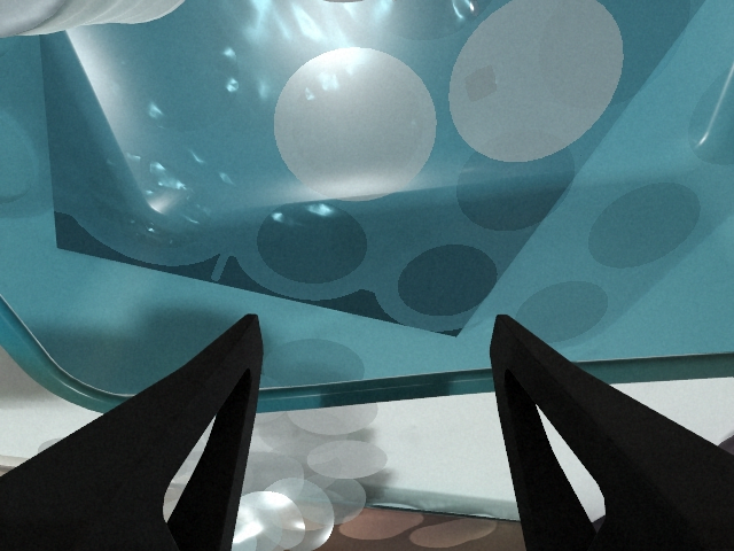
Next: the spot at pixel <87, 549> or the clear disc near <312, 427>, which is closer to the camera? The spot at pixel <87, 549>.
How distant is the spot at pixel <537, 349> from the translucent disc near <525, 91>, in cm? 11.3 cm.
Distance of the translucent disc near <525, 91> from the lens, in cm? 17.8 cm.
The spot at pixel <374, 400> is it farther from camera than the spot at pixel <522, 379>? Yes.
Distance of the spot at pixel <290, 396> from the lens, in cm? 16.9 cm.
